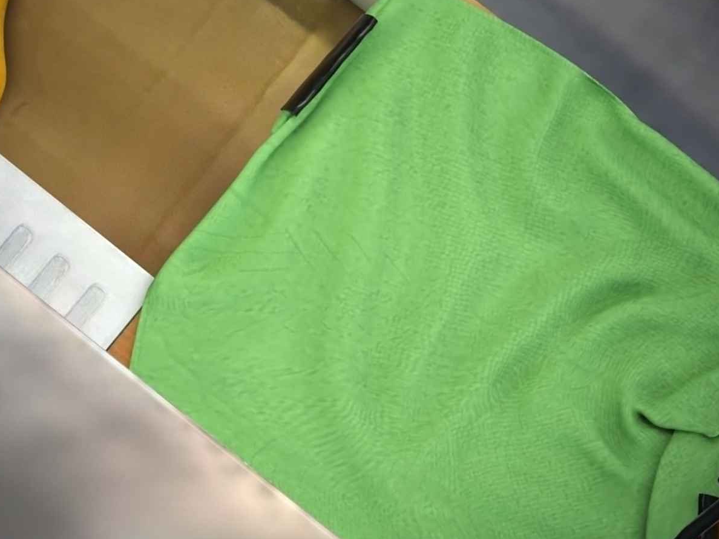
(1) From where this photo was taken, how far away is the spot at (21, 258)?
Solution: 115.0cm from the camera.
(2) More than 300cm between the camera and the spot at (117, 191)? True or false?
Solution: false
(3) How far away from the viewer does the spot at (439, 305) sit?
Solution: 113.9cm from the camera.
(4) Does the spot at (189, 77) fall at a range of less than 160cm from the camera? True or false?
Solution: true
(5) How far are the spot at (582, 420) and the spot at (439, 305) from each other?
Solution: It's about 6.9cm.
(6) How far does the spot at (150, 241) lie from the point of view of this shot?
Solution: The camera is 125.1cm from the spot at (150, 241).
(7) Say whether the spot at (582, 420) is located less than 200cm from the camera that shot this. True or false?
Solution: true
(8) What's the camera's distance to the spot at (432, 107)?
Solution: Roughly 115.6cm from the viewpoint.
